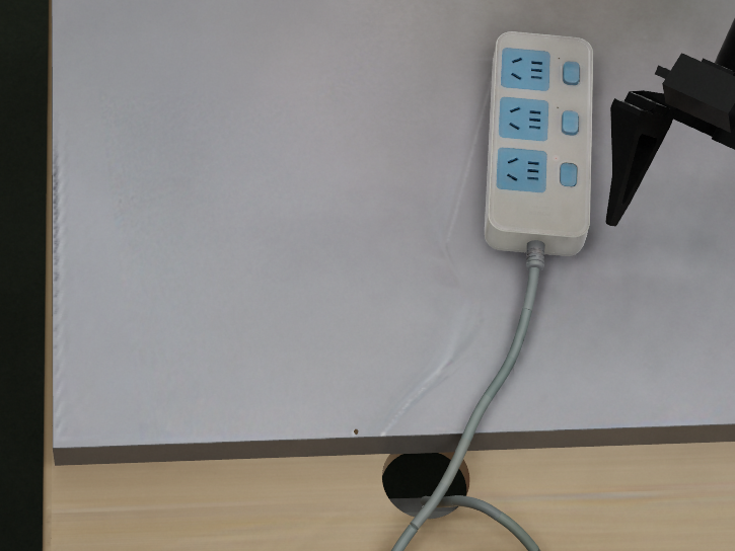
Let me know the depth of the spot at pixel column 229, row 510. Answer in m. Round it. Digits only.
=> 1.5
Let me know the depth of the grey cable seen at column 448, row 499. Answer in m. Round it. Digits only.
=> 1.5
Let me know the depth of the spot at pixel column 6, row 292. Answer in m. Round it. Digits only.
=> 2.3
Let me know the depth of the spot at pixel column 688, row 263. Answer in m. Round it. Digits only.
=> 1.6
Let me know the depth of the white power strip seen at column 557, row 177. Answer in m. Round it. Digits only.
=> 1.6
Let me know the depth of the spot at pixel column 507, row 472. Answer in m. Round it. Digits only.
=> 1.5
